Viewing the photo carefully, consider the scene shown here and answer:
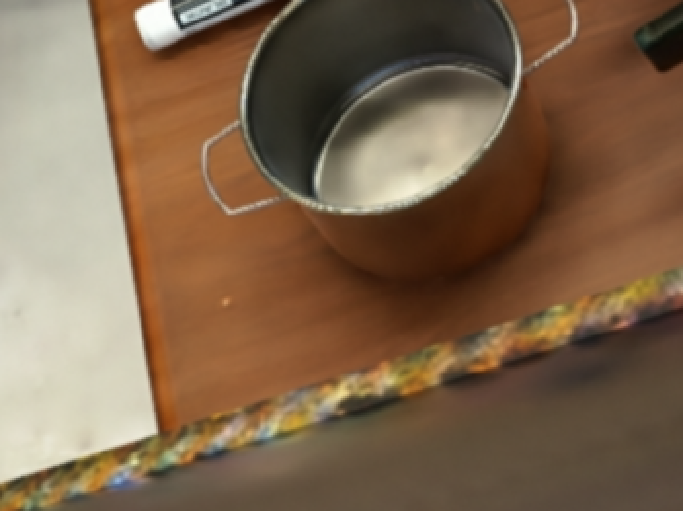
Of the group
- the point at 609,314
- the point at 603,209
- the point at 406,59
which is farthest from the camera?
the point at 406,59

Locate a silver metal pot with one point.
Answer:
(412, 190)

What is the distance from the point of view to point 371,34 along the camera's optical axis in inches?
20.03

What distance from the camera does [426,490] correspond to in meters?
0.36

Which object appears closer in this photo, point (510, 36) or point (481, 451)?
point (481, 451)

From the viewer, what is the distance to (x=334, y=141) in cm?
53.0

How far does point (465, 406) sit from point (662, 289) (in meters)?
0.05

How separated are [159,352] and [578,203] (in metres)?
0.16

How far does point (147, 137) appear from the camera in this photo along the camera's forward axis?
56.1cm

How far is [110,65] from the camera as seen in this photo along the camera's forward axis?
0.58 metres

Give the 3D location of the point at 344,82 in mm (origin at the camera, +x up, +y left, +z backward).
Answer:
(65, -1, -526)

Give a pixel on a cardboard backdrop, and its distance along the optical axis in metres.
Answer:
(596, 437), 0.350 metres

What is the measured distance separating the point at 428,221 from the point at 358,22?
8.9 centimetres

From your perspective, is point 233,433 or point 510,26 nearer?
point 233,433

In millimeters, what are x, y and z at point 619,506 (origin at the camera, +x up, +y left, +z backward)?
(-74, -82, -419)

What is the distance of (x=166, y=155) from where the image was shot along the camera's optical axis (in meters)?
0.56

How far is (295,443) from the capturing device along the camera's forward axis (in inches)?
12.38

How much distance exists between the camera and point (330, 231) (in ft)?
1.57

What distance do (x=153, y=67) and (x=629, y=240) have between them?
213mm
